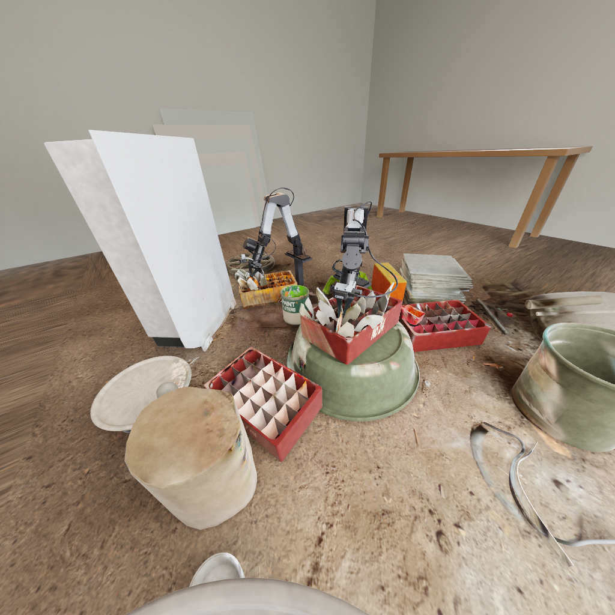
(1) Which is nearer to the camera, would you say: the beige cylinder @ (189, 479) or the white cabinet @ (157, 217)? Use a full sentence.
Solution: The nearer to the camera, of the beige cylinder @ (189, 479) and the white cabinet @ (157, 217), is the beige cylinder.
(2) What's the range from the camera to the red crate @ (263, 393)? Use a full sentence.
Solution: The camera depth at the red crate @ (263, 393) is 87.6 centimeters.
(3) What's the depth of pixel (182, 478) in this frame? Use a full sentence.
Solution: The distance from the camera to pixel (182, 478) is 49.4 centimeters.
